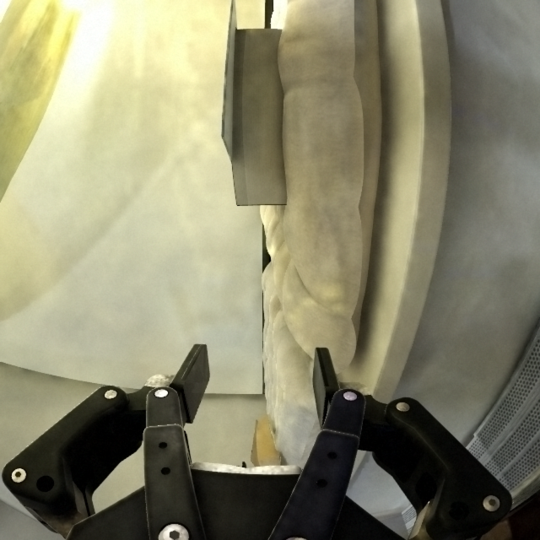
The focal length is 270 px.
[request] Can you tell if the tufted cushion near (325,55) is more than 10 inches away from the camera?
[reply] no
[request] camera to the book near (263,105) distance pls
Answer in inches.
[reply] 6.6 inches
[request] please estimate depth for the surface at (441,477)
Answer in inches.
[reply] 1.9 inches
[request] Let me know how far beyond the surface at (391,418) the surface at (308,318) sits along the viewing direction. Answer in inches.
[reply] 5.5 inches
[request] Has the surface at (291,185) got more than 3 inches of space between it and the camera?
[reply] yes
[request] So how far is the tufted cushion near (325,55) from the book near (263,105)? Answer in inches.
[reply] 2.3 inches
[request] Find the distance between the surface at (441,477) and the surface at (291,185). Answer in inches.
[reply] 7.0 inches
